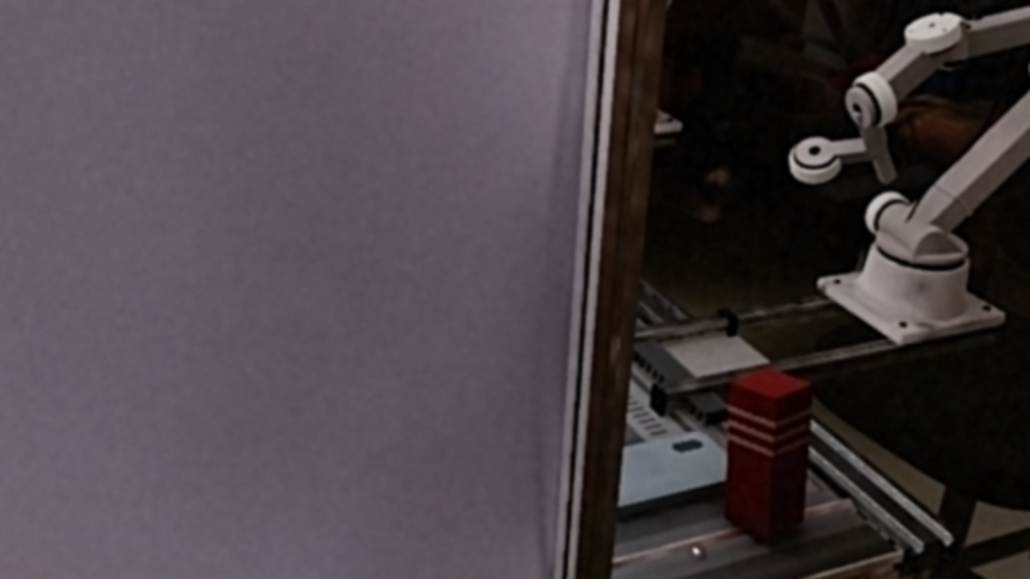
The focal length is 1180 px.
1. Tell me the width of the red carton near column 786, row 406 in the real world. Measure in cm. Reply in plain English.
Approximately 6.4 centimeters.
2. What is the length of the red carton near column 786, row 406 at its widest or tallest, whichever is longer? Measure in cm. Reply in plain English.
Looks like 13.2 centimeters.
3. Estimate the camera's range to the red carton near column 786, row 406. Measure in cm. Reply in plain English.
Looks like 89.7 centimeters.
